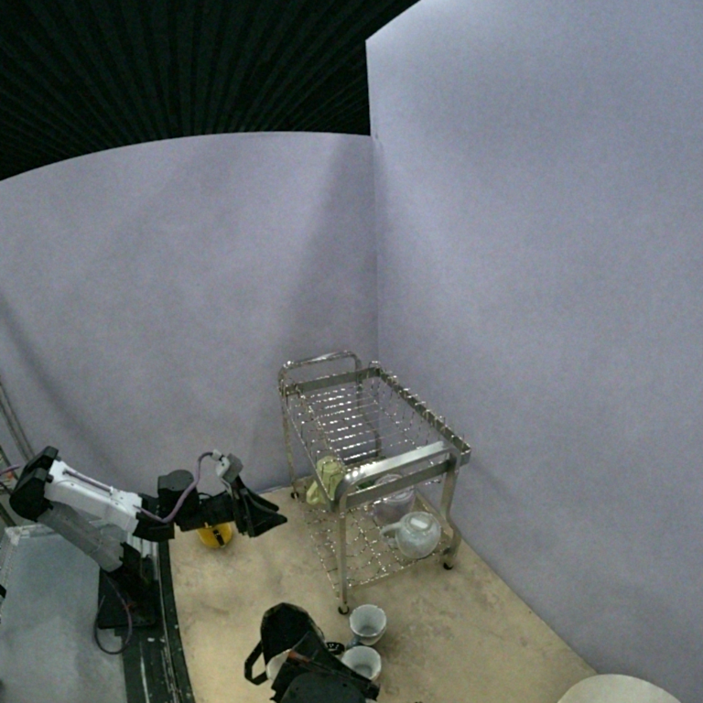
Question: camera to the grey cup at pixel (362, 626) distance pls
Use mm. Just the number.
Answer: 547

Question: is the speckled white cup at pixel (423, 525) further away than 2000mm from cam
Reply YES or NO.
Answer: NO

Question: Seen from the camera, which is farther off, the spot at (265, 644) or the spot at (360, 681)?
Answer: spot at (265, 644)

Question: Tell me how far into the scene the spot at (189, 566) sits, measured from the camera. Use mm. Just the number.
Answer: 671

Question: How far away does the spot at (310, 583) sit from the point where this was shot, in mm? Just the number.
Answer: 657

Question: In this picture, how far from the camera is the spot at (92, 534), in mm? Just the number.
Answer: 470

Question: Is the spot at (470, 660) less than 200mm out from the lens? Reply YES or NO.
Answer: NO

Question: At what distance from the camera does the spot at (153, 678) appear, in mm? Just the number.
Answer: 381

